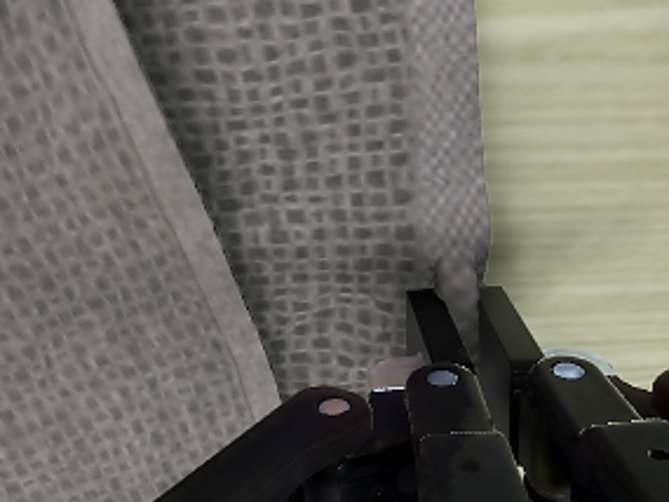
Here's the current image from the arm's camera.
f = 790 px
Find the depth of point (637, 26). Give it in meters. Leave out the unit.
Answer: 0.17
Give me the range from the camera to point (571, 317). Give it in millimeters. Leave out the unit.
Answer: 197
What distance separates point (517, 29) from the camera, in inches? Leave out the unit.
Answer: 7
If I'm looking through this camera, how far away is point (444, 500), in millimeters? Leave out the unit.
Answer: 92
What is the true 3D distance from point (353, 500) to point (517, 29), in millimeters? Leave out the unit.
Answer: 105
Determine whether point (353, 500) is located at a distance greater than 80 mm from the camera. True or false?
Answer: True
